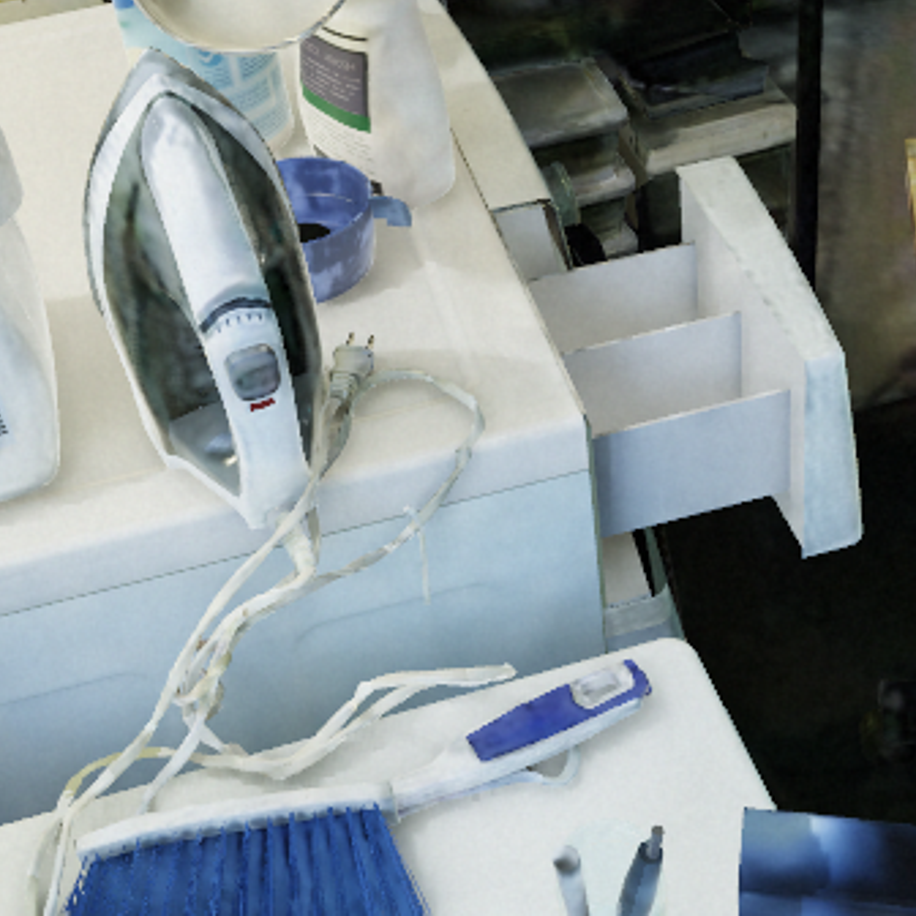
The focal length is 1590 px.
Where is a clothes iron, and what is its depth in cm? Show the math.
Position in the image: (181, 312)
Edges: (101, 315), (307, 266)
Size in pixels = √((307 − 101)² + (315 − 266)²) = 212 px
Physical size ≈ 11.4 cm
Depth = focal length × physical size ÷ size in pixels = 1590 × 11.4 ÷ 212 = 85.5 cm
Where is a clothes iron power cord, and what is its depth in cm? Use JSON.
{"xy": [475, 434], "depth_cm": 88.1}
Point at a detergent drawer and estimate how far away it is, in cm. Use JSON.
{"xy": [723, 325], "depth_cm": 101.9}
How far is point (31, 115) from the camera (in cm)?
125.1
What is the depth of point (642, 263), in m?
1.083
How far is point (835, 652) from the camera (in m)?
2.016
